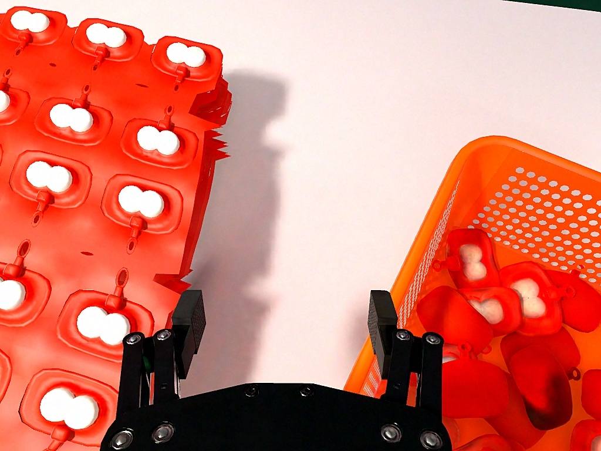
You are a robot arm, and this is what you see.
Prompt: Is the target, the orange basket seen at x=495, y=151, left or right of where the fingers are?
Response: Looks like right.

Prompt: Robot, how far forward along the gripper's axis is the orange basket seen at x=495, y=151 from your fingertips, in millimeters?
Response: Still 118 mm.

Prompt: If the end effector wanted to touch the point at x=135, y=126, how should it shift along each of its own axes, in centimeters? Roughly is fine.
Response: The hand-frame displacement from the fingertips to the point at x=135, y=126 is 10 cm to the left, 5 cm up and 13 cm forward.

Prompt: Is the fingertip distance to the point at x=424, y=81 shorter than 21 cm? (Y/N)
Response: N

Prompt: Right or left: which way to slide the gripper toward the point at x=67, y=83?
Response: Going by the photo, left.

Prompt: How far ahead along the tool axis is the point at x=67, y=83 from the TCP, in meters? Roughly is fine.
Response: 0.15 m forward.

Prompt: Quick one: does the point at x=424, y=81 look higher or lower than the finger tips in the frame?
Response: In the frame, the point at x=424, y=81 appears higher than the finger tips.

